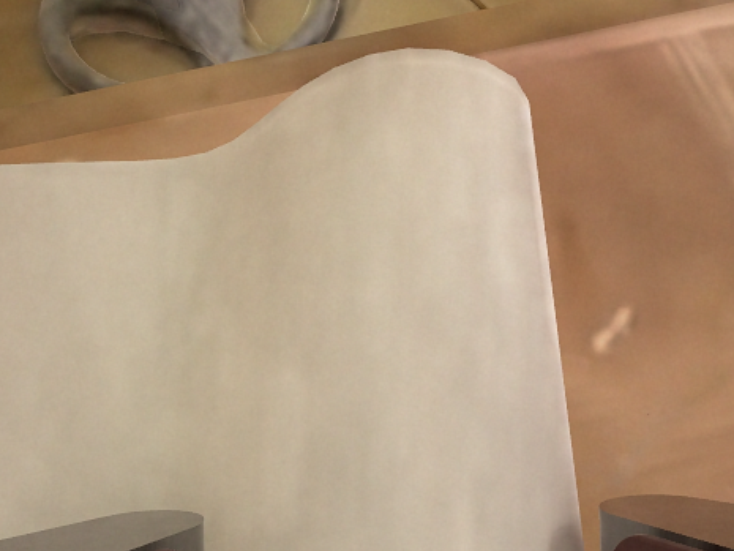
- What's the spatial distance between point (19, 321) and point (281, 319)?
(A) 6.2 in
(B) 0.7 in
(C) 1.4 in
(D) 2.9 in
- D
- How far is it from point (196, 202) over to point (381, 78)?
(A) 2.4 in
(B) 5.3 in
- A
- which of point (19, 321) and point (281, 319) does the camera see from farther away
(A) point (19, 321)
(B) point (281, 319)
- A
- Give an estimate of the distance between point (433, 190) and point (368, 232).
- 0.7 in
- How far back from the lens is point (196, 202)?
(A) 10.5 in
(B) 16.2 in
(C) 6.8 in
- A
